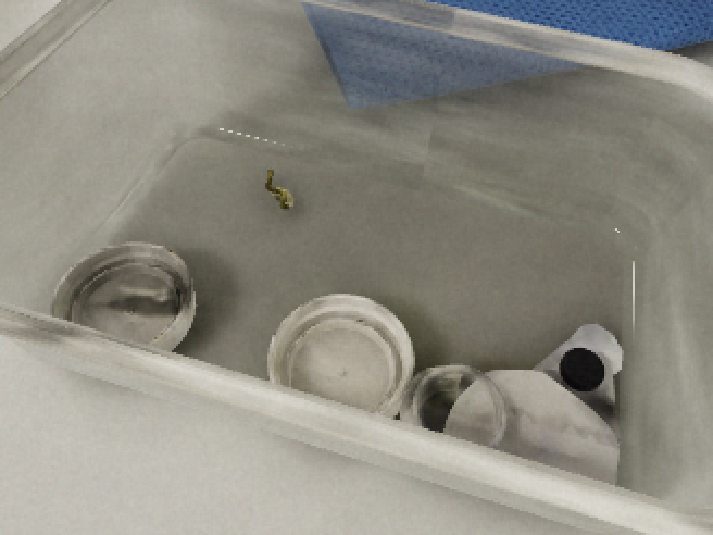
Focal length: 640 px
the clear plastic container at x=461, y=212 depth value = 0.19 m
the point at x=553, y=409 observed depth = 0.14 m
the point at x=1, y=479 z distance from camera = 0.14 m
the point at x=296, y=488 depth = 0.14 m
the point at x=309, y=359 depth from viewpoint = 0.16 m
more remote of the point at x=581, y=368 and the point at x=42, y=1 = the point at x=42, y=1
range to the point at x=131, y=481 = 0.14 m
